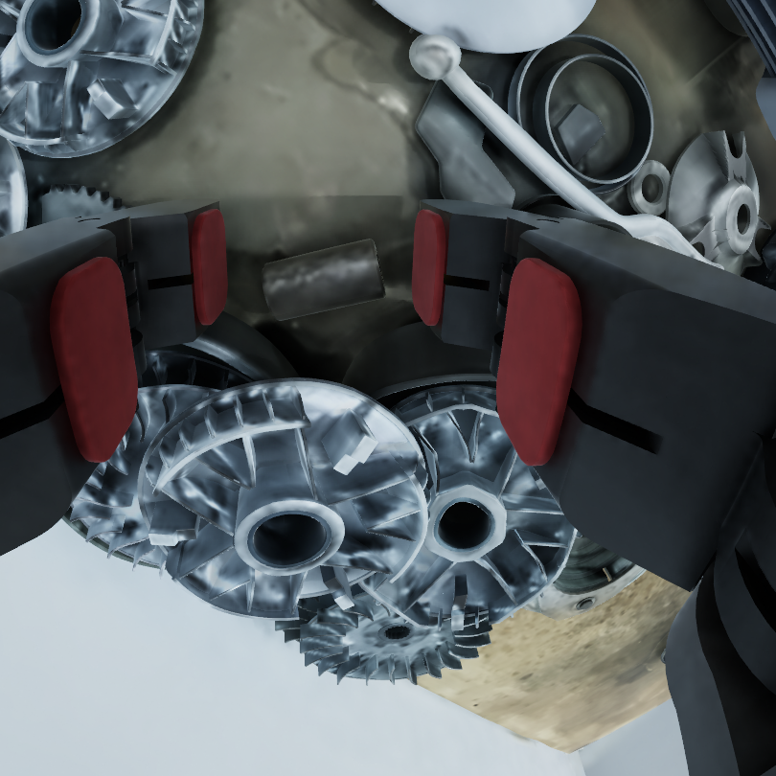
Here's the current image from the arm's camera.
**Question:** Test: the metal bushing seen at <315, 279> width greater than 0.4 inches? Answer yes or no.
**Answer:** yes

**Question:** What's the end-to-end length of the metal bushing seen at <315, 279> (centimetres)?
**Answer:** It comes to about 4.5 centimetres.

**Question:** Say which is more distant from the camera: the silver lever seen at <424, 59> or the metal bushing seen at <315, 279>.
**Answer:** The metal bushing is further.

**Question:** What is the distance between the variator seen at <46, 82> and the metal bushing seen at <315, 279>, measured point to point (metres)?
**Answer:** About 0.137 metres.

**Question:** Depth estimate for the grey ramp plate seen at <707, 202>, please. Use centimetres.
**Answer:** That's 16.5 centimetres.

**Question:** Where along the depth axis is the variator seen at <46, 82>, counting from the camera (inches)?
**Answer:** Around 5.9 inches.

